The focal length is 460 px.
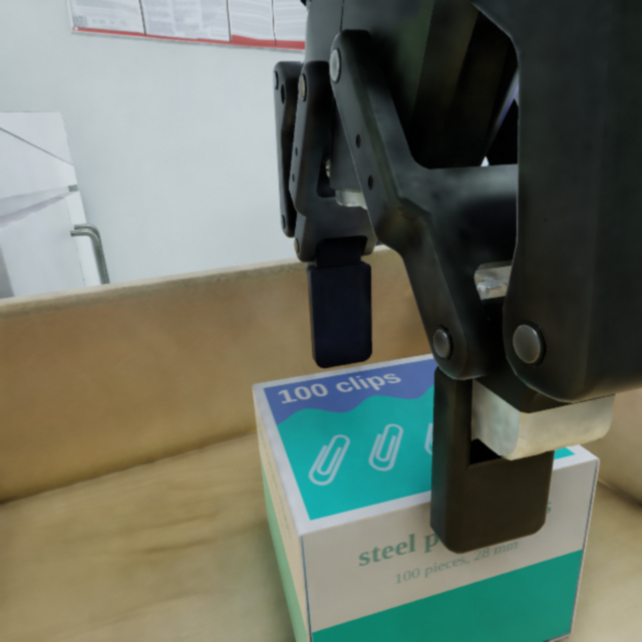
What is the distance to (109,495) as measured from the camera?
7.56 inches

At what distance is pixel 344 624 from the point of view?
3.96 inches

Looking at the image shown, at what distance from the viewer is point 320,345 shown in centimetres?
16.6

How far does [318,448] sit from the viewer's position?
4.60 inches

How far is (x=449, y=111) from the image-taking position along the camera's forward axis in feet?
0.262

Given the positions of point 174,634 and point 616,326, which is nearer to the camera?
point 616,326

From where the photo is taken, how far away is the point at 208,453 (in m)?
0.216

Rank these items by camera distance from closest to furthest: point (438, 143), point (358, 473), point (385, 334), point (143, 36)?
point (438, 143), point (358, 473), point (385, 334), point (143, 36)

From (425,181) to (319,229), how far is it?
75 millimetres

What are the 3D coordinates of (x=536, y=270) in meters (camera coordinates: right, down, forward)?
(0.023, -0.005, 0.048)

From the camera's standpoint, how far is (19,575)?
15.5 cm

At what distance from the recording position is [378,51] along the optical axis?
83mm

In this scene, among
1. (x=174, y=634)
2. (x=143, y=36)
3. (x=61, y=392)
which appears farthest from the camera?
(x=143, y=36)

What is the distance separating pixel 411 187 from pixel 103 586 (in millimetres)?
157

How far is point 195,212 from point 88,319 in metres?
0.975

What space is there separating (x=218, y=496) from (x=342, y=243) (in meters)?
0.114

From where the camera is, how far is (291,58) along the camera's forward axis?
3.609ft

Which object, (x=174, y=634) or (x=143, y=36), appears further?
(x=143, y=36)

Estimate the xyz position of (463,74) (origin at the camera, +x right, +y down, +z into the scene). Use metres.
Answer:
(0.024, -0.042, 0.078)

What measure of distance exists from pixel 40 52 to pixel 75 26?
0.283ft

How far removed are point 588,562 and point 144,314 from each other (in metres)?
0.186

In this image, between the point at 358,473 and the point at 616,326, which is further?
the point at 358,473

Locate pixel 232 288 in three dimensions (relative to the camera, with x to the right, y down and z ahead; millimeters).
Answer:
(-40, -15, 207)
